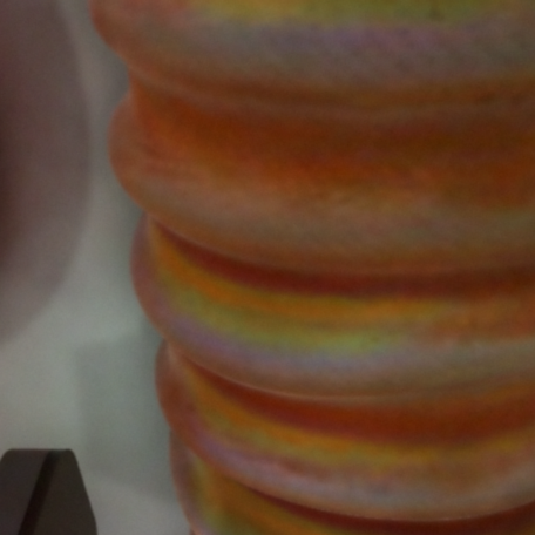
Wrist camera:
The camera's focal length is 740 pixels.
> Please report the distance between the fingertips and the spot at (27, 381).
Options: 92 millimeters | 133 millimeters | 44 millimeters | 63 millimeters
63 millimeters
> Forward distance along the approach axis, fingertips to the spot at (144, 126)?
8 millimeters
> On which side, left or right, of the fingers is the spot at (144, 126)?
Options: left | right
left
